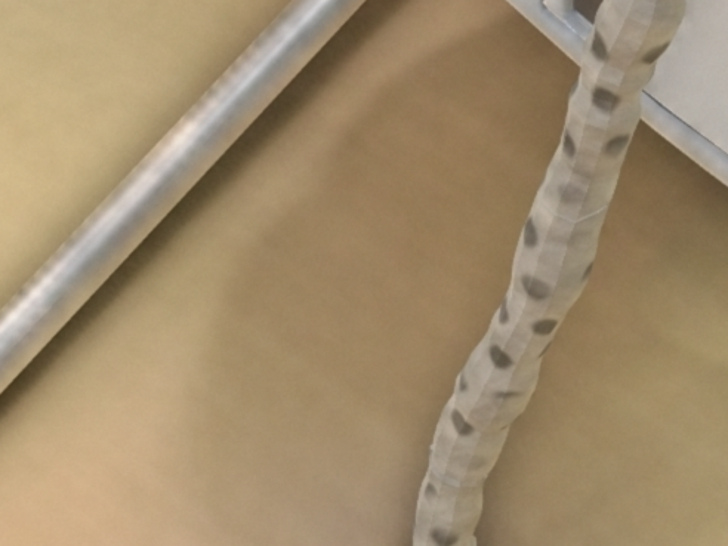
**Please give distance of the surface at (164, 142) from the speckled cord at (456, 455). Report lengths in m.**
roughly 0.059 m

**Between the surface at (184, 123) and the surface at (250, 62), what's the distance? Report lengths in m.**
roughly 0.010 m

**Find the distance between the speckled cord at (456, 455) and the camera. Report lengths in m.**
roughly 0.315 m

**Would you say the surface at (141, 178) lies more than 0.6 m from where the camera is? True or false?**
false

**how far away is the surface at (585, 51) from the camera in this shot
Report lengths in m.**
roughly 0.282 m

**Quick check: how far is the surface at (585, 51) from the surface at (656, 43)? Report lengths in m.**
roughly 0.008 m

**From where this photo was taken, how far away is the surface at (656, 43)? Report lengths in m.**
roughly 0.277 m

**Estimate how far from the lens the surface at (164, 142) is. Report lengths in m.**
roughly 0.356 m

